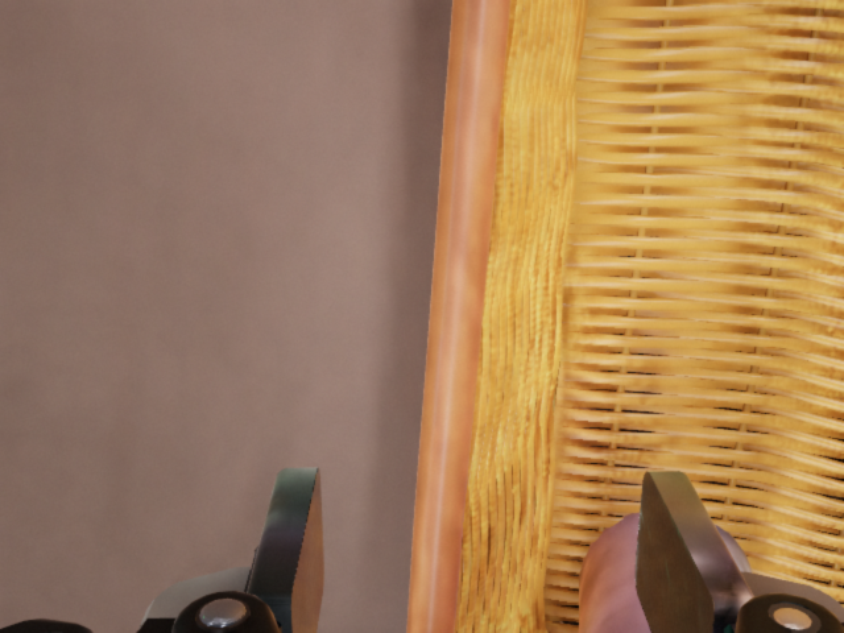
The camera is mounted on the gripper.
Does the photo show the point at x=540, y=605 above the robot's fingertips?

No.

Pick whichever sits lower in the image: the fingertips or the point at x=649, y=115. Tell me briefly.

In the image, the fingertips appear lower than the point at x=649, y=115.

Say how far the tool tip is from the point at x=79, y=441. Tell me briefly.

Around 18.6 centimetres, I'd say.

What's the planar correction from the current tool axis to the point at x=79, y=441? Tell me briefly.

Move the gripper 11.7 centimetres left and 4.8 centimetres down.

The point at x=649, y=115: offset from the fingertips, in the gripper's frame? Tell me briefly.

Move 4.8 centimetres right, 5.6 centimetres up and 10.1 centimetres forward.

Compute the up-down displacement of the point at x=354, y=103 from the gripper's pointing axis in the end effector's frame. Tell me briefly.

Estimate: 5.7 centimetres up.

